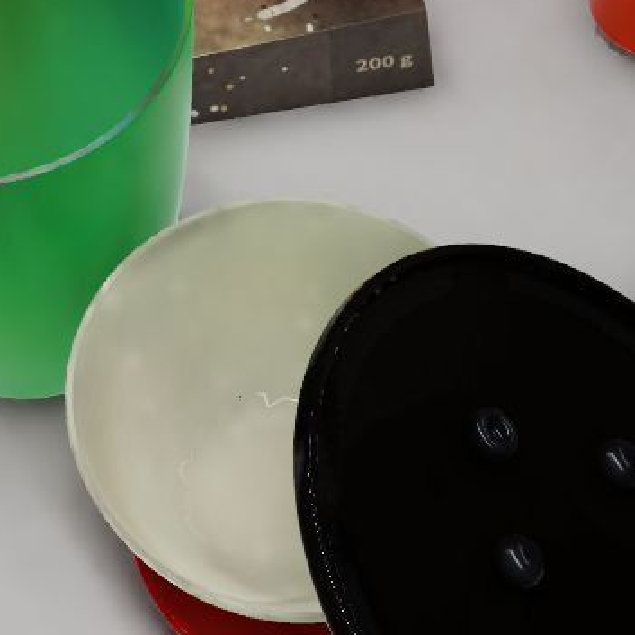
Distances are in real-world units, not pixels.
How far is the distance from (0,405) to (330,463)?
0.117 m

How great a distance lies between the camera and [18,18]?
507mm

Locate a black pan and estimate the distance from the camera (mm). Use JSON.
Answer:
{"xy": [628, 527], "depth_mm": 455}

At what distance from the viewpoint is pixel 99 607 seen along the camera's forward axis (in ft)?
1.577

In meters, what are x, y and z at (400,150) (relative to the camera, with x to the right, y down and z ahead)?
(0.017, -0.034, 0.547)

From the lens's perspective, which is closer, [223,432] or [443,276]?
[443,276]

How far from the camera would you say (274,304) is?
1.588 feet

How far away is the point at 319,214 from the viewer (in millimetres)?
471

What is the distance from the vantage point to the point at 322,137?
0.549 m

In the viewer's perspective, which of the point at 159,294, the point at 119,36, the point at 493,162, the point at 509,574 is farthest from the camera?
the point at 493,162

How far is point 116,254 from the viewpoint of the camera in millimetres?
470

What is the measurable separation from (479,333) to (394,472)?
0.039 meters

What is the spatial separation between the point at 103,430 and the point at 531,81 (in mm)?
144

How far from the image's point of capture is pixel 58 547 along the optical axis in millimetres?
489

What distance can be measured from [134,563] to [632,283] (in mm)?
115

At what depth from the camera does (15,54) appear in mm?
513

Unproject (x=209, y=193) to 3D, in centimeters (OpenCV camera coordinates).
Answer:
(-2.2, -2.5, 54.1)

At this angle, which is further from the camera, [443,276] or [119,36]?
[119,36]
